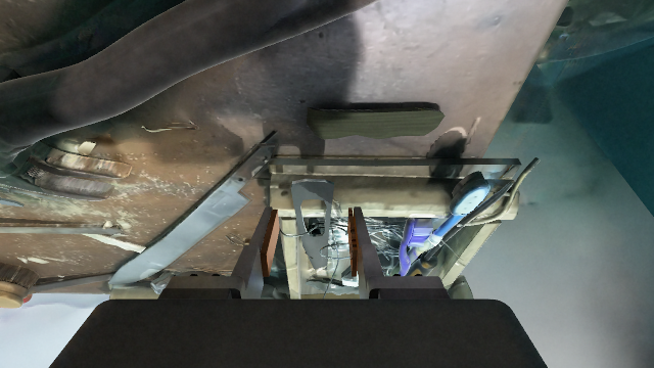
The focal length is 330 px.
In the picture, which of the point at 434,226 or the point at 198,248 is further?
the point at 198,248

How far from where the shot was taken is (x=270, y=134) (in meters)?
0.203

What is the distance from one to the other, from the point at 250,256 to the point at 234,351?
5.3cm

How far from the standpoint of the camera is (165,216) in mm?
272

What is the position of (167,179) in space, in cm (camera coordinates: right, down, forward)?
(-11.5, -0.3, 23.6)

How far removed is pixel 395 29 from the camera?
0.504 feet

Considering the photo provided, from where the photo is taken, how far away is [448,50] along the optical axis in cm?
16.2

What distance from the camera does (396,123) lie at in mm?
188

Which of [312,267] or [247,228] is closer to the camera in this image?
[247,228]

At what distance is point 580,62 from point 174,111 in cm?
86.9

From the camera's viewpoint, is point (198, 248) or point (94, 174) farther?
point (198, 248)

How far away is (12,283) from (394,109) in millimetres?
409

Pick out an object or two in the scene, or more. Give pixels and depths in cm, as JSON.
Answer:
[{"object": "purple toothbrush", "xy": [416, 230], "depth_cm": 21.5}, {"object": "blue toothbrush", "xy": [466, 193], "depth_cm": 18.6}, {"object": "large grey blade", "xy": [164, 257], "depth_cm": 31.9}, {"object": "flat grey metal strip", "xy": [312, 242], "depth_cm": 25.1}]

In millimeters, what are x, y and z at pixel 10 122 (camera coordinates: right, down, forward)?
(-152, -30, 157)

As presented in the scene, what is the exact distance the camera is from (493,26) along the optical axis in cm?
15.3

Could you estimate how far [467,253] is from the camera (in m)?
0.248

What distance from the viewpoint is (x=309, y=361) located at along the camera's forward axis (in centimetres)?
8.5

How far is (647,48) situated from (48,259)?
936 mm
